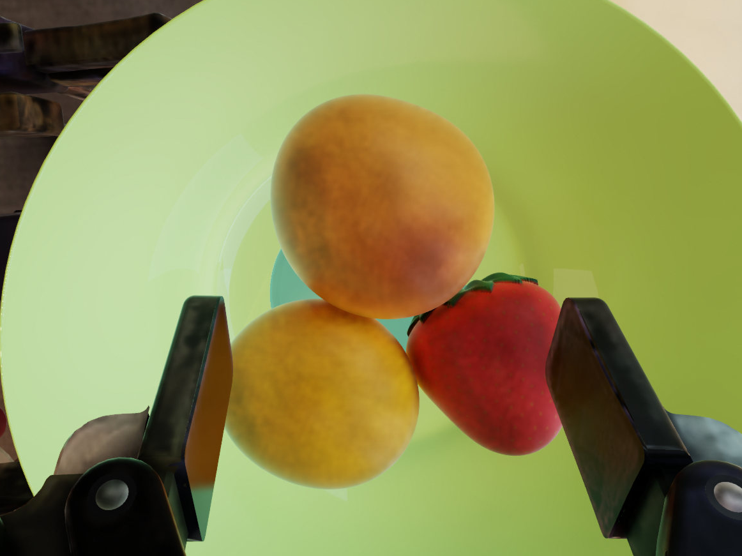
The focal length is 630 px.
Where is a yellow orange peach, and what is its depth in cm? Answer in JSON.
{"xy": [389, 231], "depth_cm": 13.8}
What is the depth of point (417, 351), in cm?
17.0
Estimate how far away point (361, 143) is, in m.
0.139
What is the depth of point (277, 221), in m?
0.156
